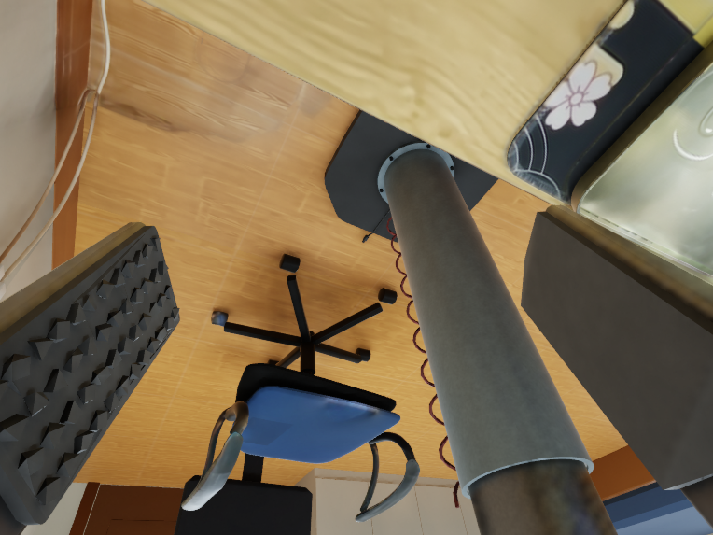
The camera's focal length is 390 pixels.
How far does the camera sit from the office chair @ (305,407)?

approximately 1.098 metres

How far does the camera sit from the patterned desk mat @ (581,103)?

approximately 0.234 metres

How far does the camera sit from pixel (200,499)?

approximately 1.002 metres

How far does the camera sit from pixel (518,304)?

approximately 1.603 metres

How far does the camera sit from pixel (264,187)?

approximately 1.105 metres

